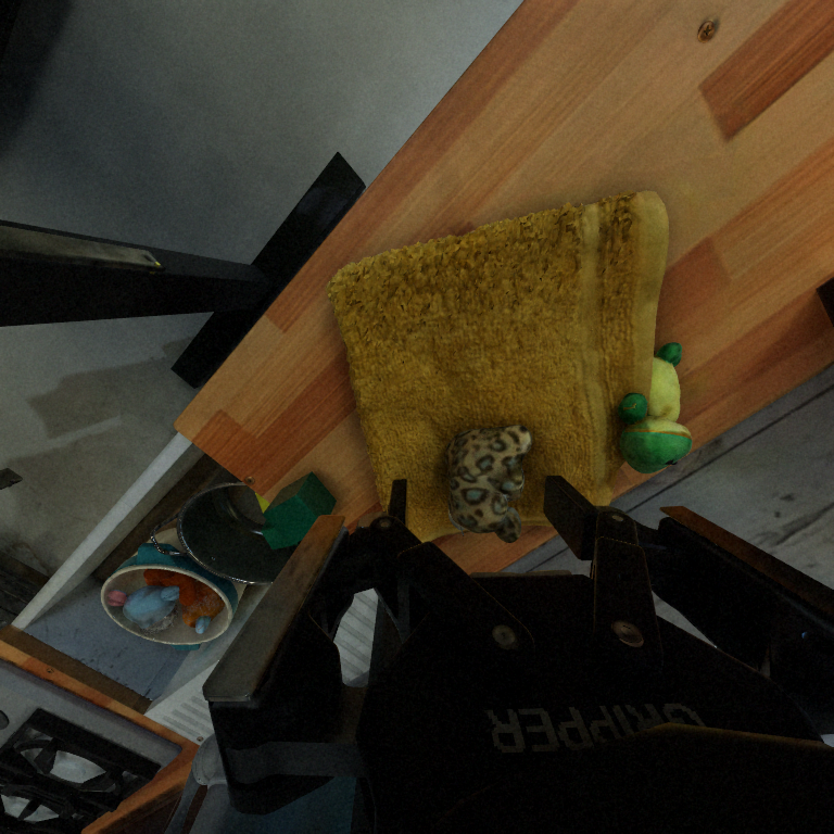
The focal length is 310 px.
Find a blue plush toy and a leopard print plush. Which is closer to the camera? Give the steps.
Blue plush toy: pixel (138, 609), depth: about 31.6 cm
Leopard print plush: pixel (484, 457), depth: about 16.2 cm
Compare the depths: 16.2 < 31.6
Answer: leopard print plush
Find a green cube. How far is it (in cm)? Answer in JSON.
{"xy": [297, 517], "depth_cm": 20.0}
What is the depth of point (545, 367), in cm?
16.8
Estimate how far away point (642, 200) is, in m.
0.14
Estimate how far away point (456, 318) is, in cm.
16.2
